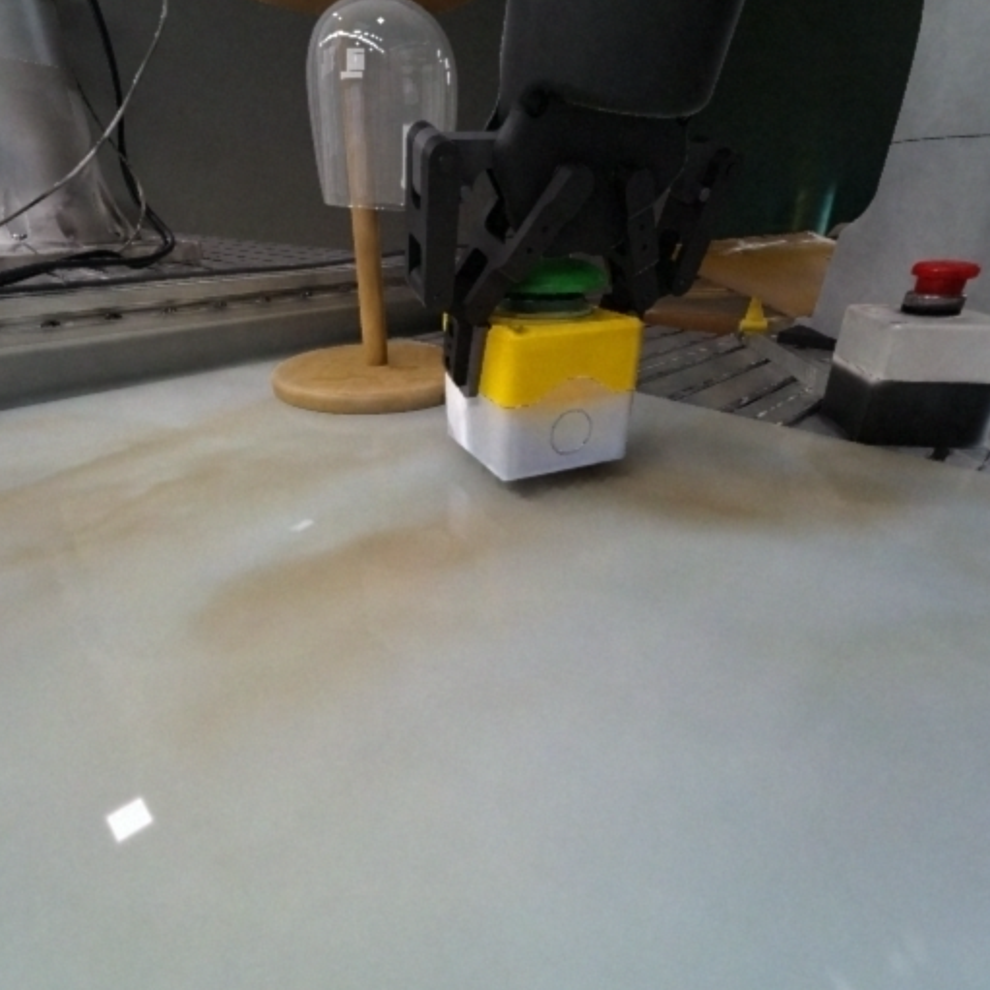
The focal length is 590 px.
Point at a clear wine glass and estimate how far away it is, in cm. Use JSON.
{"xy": [357, 88], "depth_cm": 29.9}
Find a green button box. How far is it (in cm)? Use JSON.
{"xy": [560, 415], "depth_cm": 26.6}
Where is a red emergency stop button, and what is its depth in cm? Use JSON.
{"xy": [905, 378], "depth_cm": 32.7}
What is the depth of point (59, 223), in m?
0.538
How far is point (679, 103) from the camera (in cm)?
18.8
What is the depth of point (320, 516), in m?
0.270
